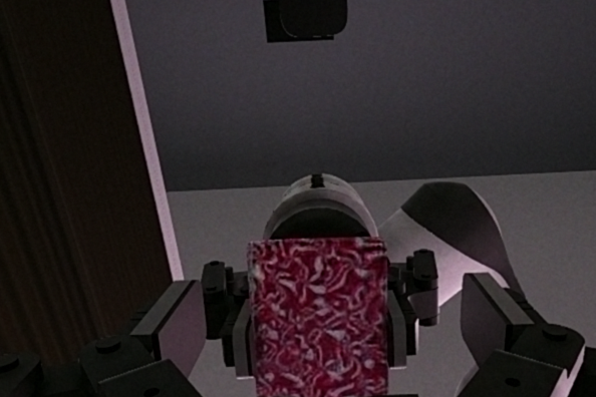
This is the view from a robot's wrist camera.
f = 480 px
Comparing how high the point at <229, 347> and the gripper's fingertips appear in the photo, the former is lower.
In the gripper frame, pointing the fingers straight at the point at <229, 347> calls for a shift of 4.2 centimetres to the left and 3.6 centimetres down.
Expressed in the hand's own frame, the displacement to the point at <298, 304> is 1.4 centimetres to the left, 2.1 centimetres down and 4.1 centimetres forward.
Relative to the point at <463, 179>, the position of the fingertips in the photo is lower.
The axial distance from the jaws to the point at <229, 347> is 3.4 centimetres.
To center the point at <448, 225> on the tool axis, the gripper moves 10.0 centimetres to the right and 4.6 centimetres down.
